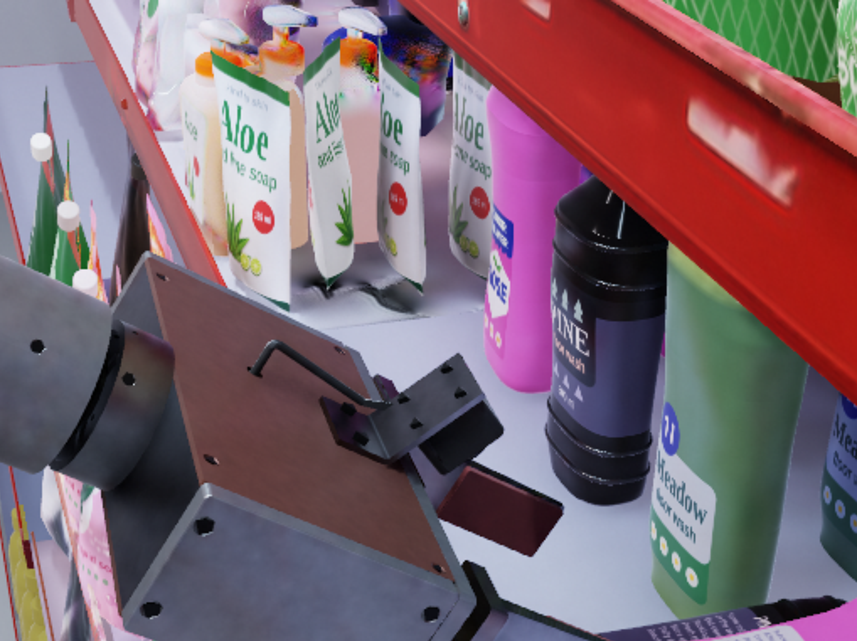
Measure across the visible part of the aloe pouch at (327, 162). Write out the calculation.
Actual size ≈ 14.8 cm
Edge pixels: (323, 49), (333, 280)
Size in the image = sqrt((333 - 323)^2 + (280 - 49)^2) = 231 px
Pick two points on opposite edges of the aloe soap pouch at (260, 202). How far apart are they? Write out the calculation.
Actual size ≈ 14.3 cm
Edge pixels: (249, 72), (270, 302)
Size in the image = sqrt((270 - 249)^2 + (302 - 72)^2) = 231 px
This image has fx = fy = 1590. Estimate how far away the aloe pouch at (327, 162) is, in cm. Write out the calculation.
Depth = focal length * actual size / size in the image = 1590 * 14.8 / 231 = 101.9 cm
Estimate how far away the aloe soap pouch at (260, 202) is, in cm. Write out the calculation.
Depth = focal length * actual size / size in the image = 1590 * 14.3 / 231 = 98.4 cm
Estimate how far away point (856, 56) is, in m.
0.29
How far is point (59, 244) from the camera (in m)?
1.41
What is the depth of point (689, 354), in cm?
67.5
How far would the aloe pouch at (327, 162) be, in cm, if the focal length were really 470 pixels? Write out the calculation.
Depth = focal length * actual size / size in the image = 470 * 14.8 / 231 = 30.1 cm
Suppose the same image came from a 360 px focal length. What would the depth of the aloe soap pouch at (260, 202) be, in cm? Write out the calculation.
Depth = focal length * actual size / size in the image = 360 * 14.3 / 231 = 22.3 cm
